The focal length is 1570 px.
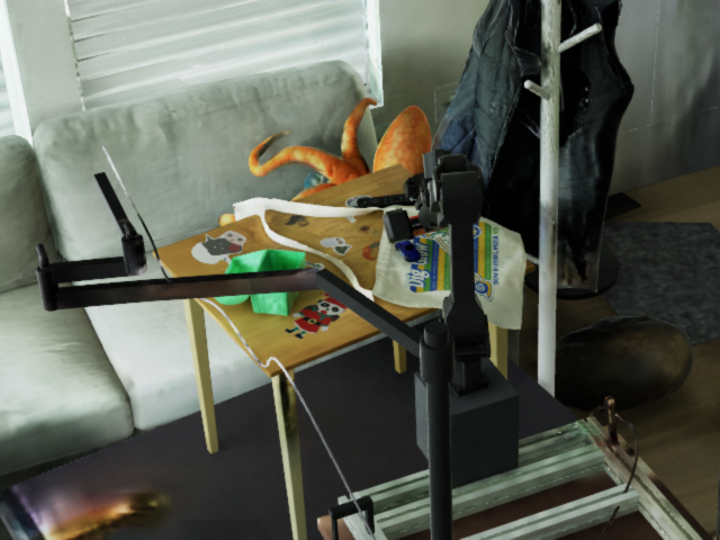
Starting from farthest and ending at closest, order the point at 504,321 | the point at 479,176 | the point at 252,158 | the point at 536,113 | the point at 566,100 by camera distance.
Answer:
the point at 252,158 > the point at 536,113 > the point at 566,100 > the point at 504,321 > the point at 479,176

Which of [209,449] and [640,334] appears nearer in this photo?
[209,449]

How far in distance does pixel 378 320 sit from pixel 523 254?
39.86 inches

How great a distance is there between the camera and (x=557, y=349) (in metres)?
4.135

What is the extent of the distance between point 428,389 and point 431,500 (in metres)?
0.199

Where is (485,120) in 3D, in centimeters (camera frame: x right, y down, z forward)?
(26.6, -31.6, 331.8)

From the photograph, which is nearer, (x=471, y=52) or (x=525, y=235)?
(x=471, y=52)

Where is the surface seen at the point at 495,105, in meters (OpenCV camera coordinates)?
(0.284, -0.345, 3.277)

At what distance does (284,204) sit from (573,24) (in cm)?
72.3

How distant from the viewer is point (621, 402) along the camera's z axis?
13.302ft

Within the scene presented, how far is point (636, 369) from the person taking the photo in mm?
4048

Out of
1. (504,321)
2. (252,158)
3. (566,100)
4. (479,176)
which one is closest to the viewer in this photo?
(479,176)

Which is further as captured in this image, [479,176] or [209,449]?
[209,449]

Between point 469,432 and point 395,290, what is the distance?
1.263 feet

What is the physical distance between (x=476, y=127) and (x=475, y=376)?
0.777 metres

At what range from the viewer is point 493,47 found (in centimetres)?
325.1

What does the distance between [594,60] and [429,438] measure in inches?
52.73

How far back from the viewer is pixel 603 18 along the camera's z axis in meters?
3.227

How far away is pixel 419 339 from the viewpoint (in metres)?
2.108

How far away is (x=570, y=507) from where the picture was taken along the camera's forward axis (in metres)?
2.770

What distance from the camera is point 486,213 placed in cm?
341.4

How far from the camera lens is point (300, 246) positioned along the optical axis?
318.0 cm

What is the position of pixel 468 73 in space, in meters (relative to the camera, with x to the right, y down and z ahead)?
(0.239, -0.432, 3.448)
